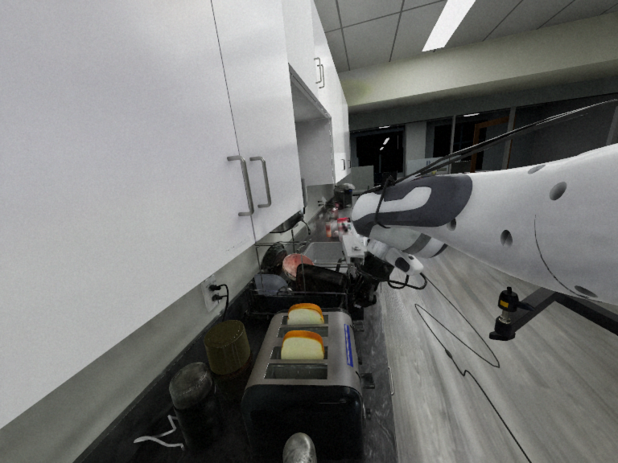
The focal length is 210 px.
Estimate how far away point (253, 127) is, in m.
0.472
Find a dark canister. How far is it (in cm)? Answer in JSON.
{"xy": [196, 434], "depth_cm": 48.1}
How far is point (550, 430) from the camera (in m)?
1.141
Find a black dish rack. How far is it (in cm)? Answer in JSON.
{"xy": [271, 305], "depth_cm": 83.8}
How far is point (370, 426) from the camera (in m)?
0.508
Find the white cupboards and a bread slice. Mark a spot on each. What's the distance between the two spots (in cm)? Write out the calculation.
White cupboards: at (249, 40), depth ≈ 46.7 cm
Bread slice: at (301, 344), depth ≈ 48.3 cm
Offset across the image ≈ 68.1 cm
Depth offset = 48.3 − 46.7 = 1.6 cm
Straight-line distance = √(offset across the image² + depth offset²) = √(68.1² + 1.6²) = 68.1 cm
